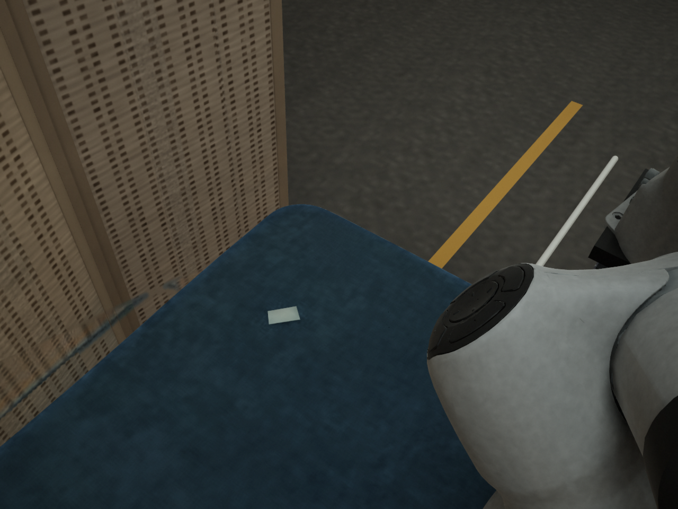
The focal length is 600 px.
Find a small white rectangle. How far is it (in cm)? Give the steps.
Location: (282, 316)
Edge pixels: (268, 317), (298, 312)
Size in pixels = √((298 - 268)² + (317 - 312)²) = 30 px
True size ≈ 3.5 cm
Depth = focal length × true size / size in pixels = 600 × 3.5 / 30 = 70.0 cm
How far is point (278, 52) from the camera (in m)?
1.197
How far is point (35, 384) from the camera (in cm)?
106.3
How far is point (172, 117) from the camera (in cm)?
107.6
